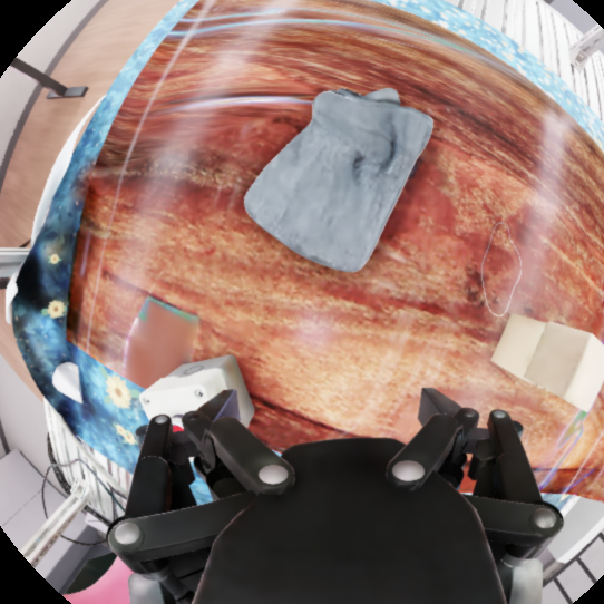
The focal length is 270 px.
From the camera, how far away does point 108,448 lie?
312 mm

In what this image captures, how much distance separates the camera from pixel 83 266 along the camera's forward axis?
10.38 inches

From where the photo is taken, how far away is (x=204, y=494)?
305mm

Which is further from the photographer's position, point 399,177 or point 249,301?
point 249,301

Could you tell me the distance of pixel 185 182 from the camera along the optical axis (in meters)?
0.25

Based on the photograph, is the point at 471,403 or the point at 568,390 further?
the point at 471,403

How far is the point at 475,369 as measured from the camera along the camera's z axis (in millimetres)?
252

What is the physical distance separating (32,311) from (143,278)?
0.614 ft

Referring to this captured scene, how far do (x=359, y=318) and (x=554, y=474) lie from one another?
50.8cm

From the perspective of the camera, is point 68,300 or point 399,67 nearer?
point 399,67

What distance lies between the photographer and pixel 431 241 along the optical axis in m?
0.24

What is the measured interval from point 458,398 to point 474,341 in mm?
69

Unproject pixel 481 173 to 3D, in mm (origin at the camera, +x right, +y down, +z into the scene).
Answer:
(193, -141, 224)

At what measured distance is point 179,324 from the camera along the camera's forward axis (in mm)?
270

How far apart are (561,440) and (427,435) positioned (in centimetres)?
47.7

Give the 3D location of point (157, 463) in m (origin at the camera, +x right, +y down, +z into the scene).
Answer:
(-0.046, 0.049, 0.065)

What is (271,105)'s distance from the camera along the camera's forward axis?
23.2cm
